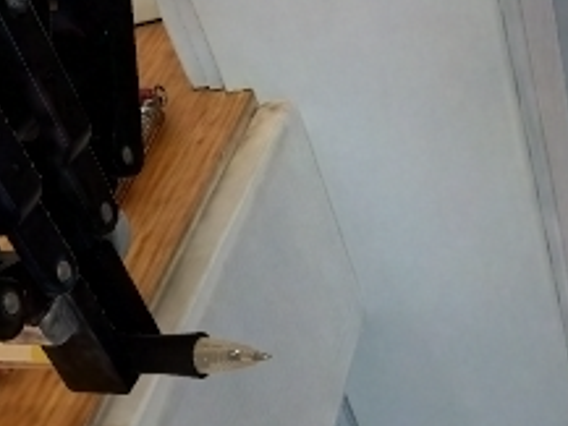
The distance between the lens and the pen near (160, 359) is 24.0 centimetres.
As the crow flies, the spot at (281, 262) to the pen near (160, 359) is 18.3 centimetres.
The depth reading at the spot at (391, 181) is 46.7 centimetres.
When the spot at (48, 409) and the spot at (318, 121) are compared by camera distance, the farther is the spot at (318, 121).
